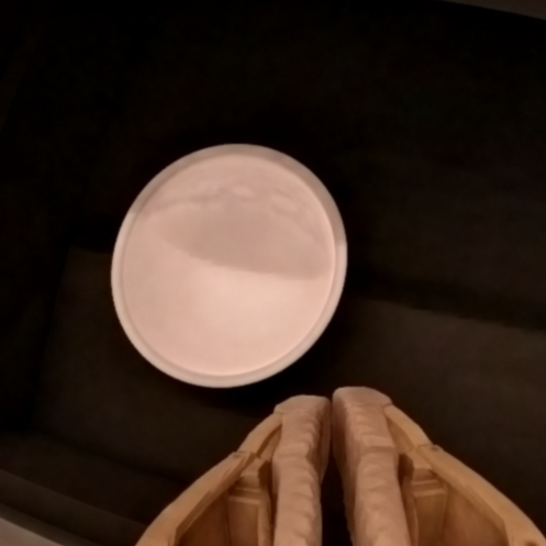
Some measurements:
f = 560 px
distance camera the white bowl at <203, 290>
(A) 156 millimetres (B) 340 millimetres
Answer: (B) 340 millimetres
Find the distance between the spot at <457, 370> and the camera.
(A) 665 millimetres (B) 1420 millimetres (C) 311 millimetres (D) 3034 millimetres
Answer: (C) 311 millimetres
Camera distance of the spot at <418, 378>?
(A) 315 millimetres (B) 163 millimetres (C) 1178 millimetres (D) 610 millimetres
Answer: (A) 315 millimetres
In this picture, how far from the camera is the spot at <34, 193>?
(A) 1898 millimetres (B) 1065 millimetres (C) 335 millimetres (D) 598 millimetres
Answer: (C) 335 millimetres
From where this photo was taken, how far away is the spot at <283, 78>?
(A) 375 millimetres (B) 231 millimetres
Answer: (A) 375 millimetres
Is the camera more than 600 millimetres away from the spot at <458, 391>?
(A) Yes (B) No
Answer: (B) No
